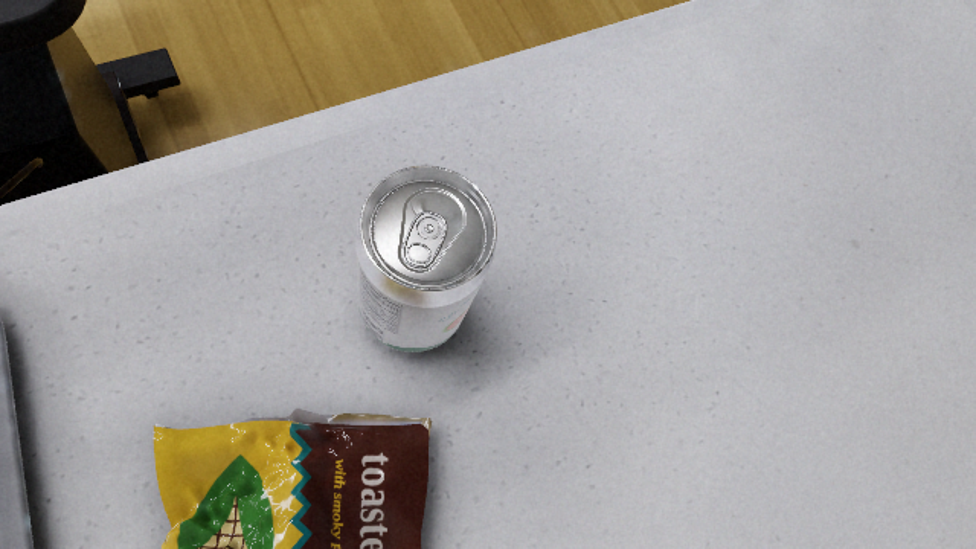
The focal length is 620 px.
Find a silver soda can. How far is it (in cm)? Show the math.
Position in the image: (424, 223)
Edges: (356, 259), (492, 259)
Apparent span = 492 - 356 = 136 px
Actual span ≈ 5.4 cm
Distance = focal length × actual span / apparent span = 620 × 5.4 / 136 = 24.6 cm
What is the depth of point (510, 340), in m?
0.345
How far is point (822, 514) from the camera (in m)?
0.344
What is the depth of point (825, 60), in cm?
46.3
